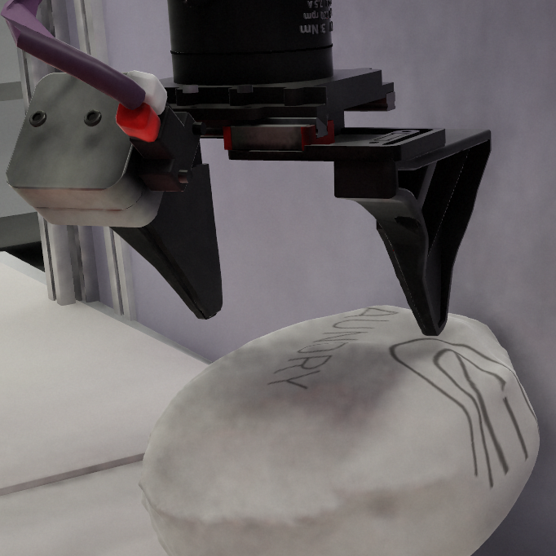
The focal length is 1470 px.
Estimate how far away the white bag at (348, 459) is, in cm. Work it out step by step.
Real span ≈ 15.3 cm
Edge pixels: (159, 542), (520, 384)
Span in the image = √((520 - 159)² + (542 - 384)²) = 394 px
Distance from the camera = focal length · real span / span in the image = 1470 · 15.3 / 394 = 57.1 cm
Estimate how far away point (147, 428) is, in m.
0.793
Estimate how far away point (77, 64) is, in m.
0.404
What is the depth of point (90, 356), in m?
0.930
